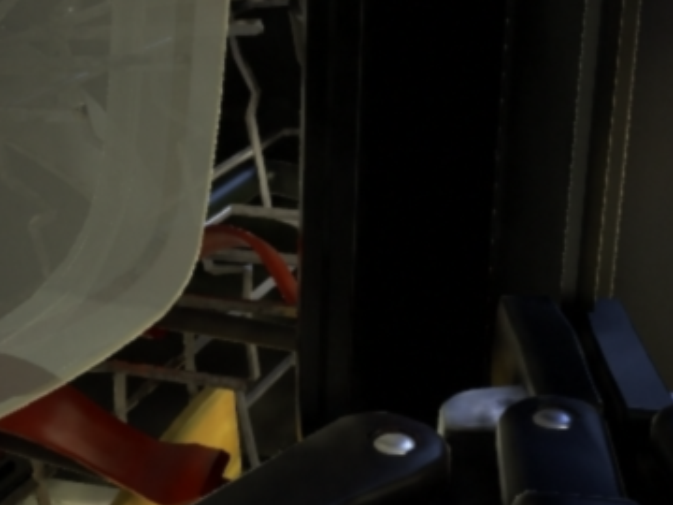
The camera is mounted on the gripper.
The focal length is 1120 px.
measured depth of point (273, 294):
803 mm
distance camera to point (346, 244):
301 mm
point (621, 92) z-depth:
163 mm
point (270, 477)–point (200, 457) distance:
176 mm
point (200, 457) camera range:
283 mm
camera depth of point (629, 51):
161 mm
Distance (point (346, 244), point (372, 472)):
189 mm
